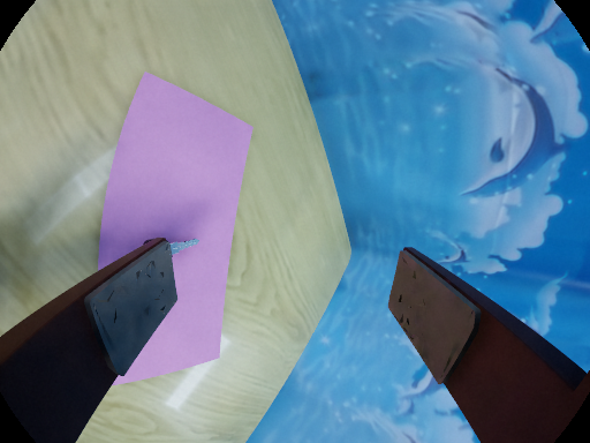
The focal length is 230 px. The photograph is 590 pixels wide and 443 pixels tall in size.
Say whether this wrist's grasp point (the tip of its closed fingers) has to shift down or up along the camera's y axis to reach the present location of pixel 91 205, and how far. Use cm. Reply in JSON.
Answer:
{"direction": "up", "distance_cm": 2.8}

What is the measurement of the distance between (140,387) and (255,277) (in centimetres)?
15.1

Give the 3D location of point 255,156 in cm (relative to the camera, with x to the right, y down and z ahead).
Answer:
(-3.7, -6.0, 20.8)

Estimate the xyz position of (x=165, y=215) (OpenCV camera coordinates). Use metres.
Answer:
(-0.087, -0.004, 0.141)

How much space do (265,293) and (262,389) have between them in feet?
0.473

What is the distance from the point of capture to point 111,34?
8.1 cm

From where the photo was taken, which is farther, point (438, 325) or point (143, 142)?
point (143, 142)

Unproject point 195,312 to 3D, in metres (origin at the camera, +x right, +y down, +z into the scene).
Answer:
(-0.080, 0.072, 0.167)

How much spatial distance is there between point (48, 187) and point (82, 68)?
0.236ft

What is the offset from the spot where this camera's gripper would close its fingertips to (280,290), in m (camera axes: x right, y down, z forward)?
(-0.013, 0.061, 0.190)

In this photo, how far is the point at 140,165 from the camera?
4.79 inches

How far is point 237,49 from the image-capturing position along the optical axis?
0.553 ft

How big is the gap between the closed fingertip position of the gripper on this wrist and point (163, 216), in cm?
11.0

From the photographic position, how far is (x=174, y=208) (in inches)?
5.78

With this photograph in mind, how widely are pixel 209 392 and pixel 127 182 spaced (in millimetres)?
206

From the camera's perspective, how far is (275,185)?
0.237m

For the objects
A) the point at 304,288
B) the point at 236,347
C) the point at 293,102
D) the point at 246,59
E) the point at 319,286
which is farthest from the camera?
the point at 319,286

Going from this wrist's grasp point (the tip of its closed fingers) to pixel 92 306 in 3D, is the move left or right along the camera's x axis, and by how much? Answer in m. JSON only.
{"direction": "left", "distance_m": 0.036}

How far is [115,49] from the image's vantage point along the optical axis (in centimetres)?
8.8

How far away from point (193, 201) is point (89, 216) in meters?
0.076

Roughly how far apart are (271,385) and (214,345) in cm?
14.7

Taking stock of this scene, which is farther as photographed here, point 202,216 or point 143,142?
point 202,216

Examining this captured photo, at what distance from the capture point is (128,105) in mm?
108

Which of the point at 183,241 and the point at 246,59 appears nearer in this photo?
the point at 183,241

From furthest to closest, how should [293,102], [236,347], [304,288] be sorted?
[304,288] → [293,102] → [236,347]

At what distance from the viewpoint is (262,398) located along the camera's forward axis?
0.253 m

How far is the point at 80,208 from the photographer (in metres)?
0.094
